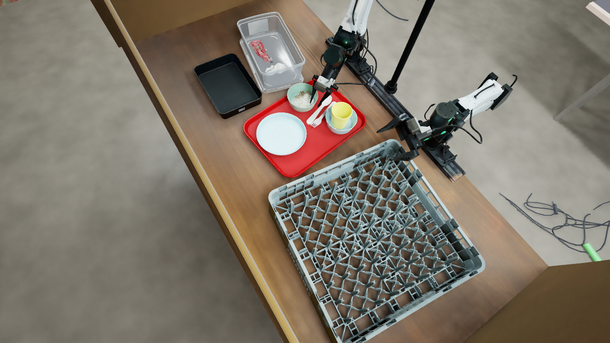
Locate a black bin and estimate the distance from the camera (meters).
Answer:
(217, 74), 1.343 meters

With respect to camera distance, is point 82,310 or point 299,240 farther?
point 82,310

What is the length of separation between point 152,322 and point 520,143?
2.473 metres

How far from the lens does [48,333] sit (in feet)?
5.145

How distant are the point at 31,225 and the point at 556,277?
2389mm

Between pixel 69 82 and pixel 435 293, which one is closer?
pixel 435 293

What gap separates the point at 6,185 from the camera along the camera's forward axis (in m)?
1.886

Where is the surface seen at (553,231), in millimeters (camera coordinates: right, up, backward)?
(1464, -356, -1921)

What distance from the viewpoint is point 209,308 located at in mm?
1652

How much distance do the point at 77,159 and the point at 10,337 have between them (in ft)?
3.179

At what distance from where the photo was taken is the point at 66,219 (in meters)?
1.814

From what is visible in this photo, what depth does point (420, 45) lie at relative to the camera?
256.1 cm

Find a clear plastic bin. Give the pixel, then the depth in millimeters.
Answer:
[280, 52], 1404 millimeters

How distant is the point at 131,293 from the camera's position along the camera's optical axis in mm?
1665

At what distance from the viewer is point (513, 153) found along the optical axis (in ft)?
7.082

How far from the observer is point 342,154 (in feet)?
3.962

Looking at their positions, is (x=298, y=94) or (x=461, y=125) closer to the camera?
(x=461, y=125)

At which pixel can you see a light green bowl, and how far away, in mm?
(303, 86), 1289 mm

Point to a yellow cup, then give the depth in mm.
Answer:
(345,112), 1230 mm

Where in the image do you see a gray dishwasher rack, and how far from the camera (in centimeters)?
(473, 265), 98.7 centimeters

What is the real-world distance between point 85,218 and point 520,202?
2.565m

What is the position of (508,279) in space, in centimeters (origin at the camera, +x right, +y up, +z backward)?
(64.6, -34.5, -103.4)

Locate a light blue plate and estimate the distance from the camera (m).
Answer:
(284, 138), 1.215 m
